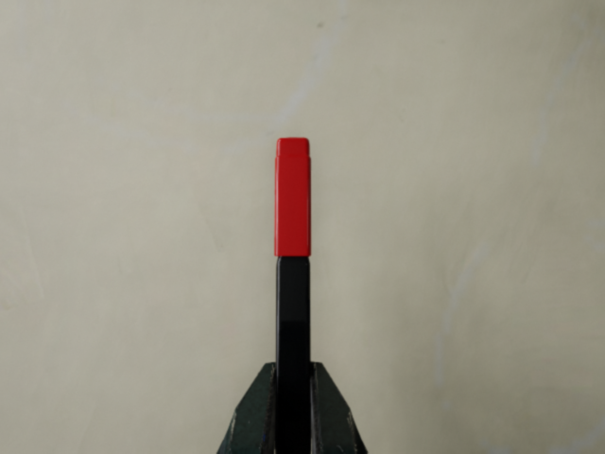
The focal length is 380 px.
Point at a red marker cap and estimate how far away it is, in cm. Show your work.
Location: (297, 222)
Edge pixels: (293, 137), (293, 256)
Span in pixels = 256 - 137 = 119 px
Real span ≈ 3.5 cm
Depth = focal length · real span / span in pixels = 380 · 3.5 / 119 = 11.2 cm
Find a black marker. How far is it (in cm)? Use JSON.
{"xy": [300, 326], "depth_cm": 10.5}
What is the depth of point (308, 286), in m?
0.106
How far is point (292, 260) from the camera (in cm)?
10.7
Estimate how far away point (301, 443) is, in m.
0.101
